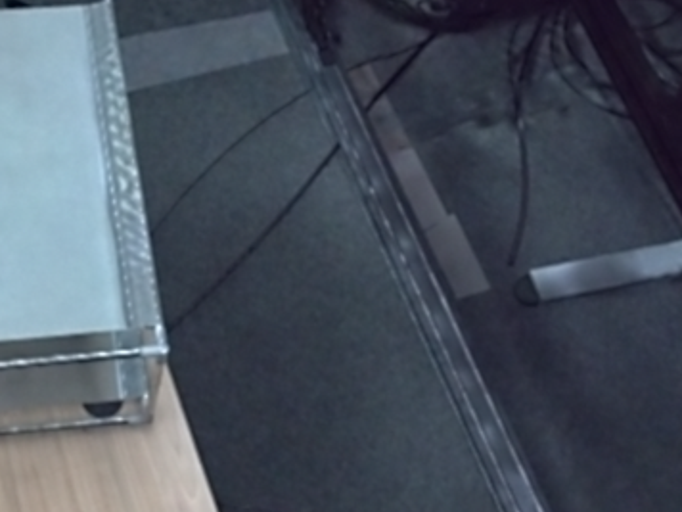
> Let me know the depth of the spot at 522,202. [meters] Round it. Leave out the unit.
2.4
> If I drew a straight line from the spot at 123,390 to the spot at 522,202, how long would it be (meters)? Round it. Leave out the unit.
1.2
> In this picture, how far from the camera is the spot at 177,357 (meters)? Round it. Leave out the unit.
2.1
> Which one is deeper in the image, the spot at 571,261 or the spot at 123,390?
spot at 571,261
> I'd like the distance from the camera to the spot at 16,482. [meters] Round it. Leave out the unit.
1.3
> What's the 3D distance the spot at 58,85 to the spot at 16,482 (meters)? Round it. Leave out the unit.
0.4
